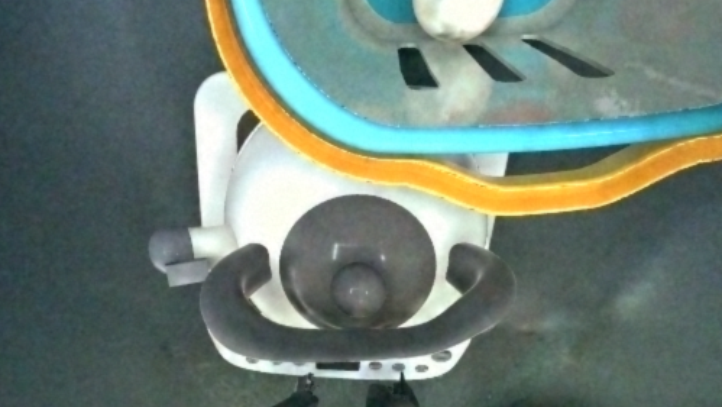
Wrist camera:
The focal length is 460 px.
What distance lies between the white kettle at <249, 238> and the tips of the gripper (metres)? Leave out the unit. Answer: 0.090
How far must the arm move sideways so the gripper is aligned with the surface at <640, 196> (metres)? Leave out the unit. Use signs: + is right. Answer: +0.173
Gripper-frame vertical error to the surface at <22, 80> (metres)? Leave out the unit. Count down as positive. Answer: -0.064
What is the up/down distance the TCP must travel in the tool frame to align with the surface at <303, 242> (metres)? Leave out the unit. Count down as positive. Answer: -0.015
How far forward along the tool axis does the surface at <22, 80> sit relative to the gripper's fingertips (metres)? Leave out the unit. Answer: 0.175
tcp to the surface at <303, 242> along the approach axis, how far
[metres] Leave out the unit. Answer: 0.066
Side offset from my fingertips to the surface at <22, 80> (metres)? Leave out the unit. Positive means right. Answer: -0.173
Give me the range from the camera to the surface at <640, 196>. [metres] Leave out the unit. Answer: 0.275
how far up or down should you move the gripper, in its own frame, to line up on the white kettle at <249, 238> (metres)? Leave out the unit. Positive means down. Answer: -0.011
